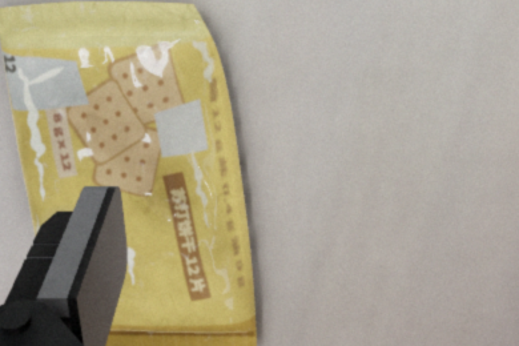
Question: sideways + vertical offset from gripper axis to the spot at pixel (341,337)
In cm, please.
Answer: 1.4 cm to the right and 16.3 cm down should do it.

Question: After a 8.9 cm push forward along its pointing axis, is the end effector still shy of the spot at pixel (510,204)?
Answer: yes

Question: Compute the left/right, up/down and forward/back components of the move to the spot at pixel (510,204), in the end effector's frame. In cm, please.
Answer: The hand-frame displacement from the fingertips to the spot at pixel (510,204) is 8.5 cm to the right, 9.7 cm down and 14.5 cm forward.

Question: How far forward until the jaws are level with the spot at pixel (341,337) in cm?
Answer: 13.6 cm or so.

